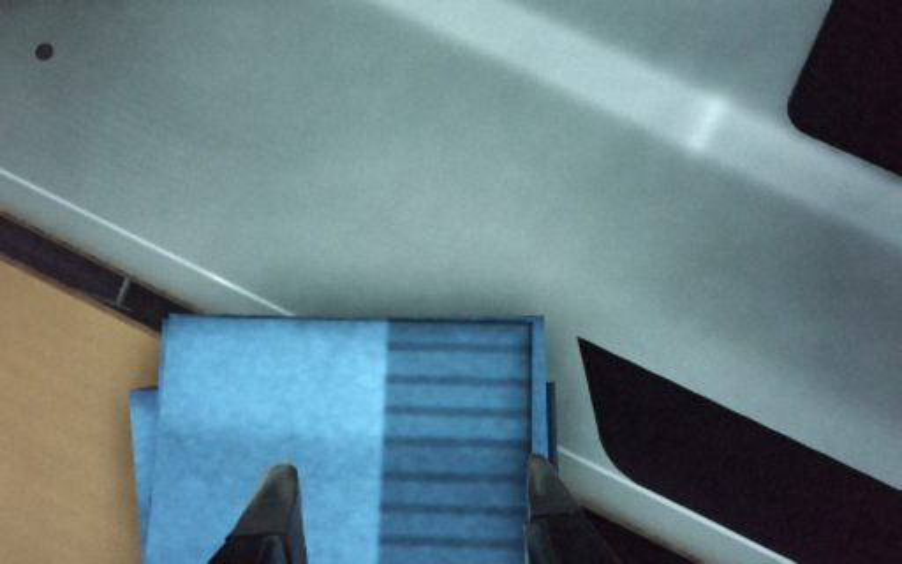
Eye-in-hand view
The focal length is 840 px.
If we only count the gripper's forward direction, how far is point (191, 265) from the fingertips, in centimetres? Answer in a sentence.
The forward offset of point (191, 265) from the gripper's fingertips along the tool axis is 12.1 cm.
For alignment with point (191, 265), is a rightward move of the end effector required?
Nope
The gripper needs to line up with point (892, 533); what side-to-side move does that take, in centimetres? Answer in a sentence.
The side offset from the fingertips to point (892, 533) works out to 11.6 cm to the right.
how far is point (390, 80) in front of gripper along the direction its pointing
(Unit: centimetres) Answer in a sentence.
Only counting the approach direction, point (390, 80) is forward of the fingertip plane by 14.7 cm.
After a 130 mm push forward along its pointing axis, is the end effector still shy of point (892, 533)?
Nope
